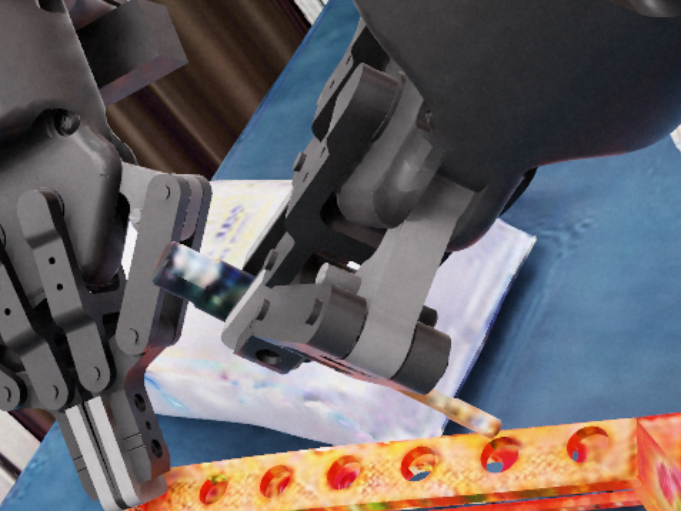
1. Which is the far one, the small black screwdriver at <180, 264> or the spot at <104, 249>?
spot at <104, 249>
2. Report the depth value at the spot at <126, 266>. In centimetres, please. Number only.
58.8
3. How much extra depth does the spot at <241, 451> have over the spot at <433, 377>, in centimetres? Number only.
32.5
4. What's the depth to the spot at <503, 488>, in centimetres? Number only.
34.2
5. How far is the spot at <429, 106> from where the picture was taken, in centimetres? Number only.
20.8
